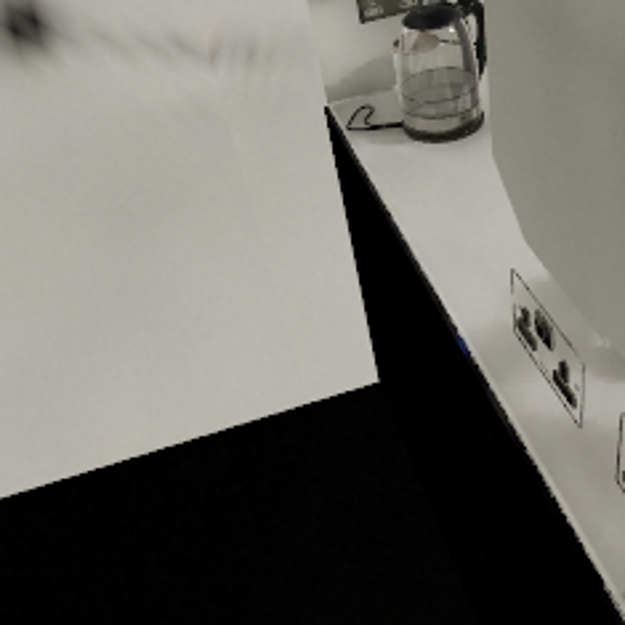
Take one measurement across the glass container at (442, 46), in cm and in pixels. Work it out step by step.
Actual span ~ 24.0 cm
Edges: (442, 0), (442, 130)
Span in pixels = 130 - 0 = 130 px
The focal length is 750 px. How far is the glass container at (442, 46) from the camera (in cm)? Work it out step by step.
Depth = focal length * actual span / span in pixels = 750 * 24.0 / 130 = 138.5 cm
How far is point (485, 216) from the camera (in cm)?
125.7
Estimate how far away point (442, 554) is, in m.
1.761
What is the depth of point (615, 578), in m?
0.732
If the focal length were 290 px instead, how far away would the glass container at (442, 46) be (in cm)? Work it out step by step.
Depth = focal length * actual span / span in pixels = 290 * 24.0 / 130 = 53.5 cm
